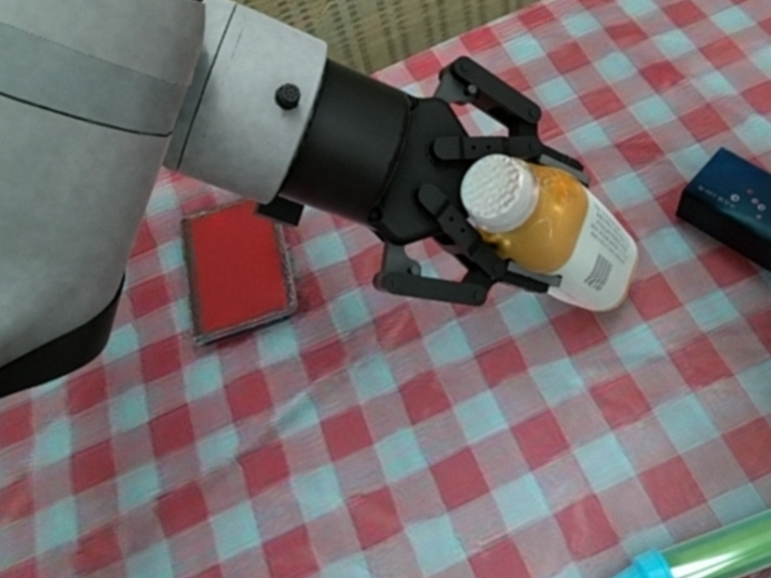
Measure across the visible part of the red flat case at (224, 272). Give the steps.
Real size ~ 8.6 cm
Edge pixels: (185, 281), (288, 259)
Size in pixels = sqrt((288 - 185)**2 + (281 - 259)**2) = 105 px
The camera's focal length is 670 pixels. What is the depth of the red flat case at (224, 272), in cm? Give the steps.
Depth = focal length * real size / size in pixels = 670 * 8.6 / 105 = 54.9 cm
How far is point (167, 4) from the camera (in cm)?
21.3
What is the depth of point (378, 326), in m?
0.515
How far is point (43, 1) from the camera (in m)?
0.190
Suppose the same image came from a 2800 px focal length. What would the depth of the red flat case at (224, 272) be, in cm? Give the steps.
Depth = focal length * real size / size in pixels = 2800 * 8.6 / 105 = 229.3 cm
